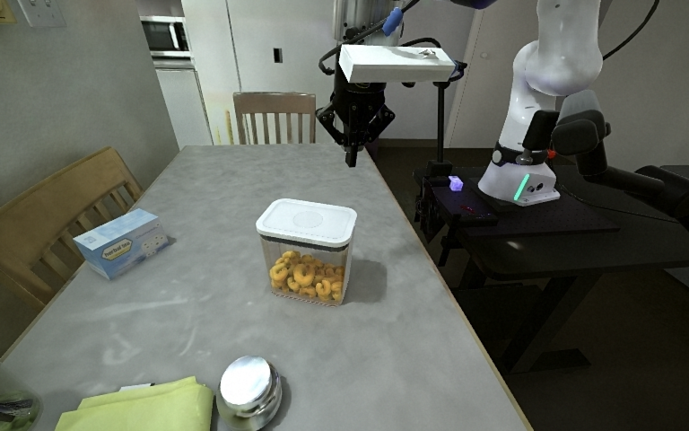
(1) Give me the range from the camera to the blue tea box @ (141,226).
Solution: That's 581 mm.
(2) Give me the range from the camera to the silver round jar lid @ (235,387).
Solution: That's 349 mm.
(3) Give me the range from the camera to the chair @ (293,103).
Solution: That's 1484 mm.
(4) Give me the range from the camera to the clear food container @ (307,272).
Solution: That's 484 mm.
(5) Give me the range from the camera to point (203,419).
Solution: That's 348 mm.
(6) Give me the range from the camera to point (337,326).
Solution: That's 494 mm.
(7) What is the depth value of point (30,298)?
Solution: Maybe 526 mm.
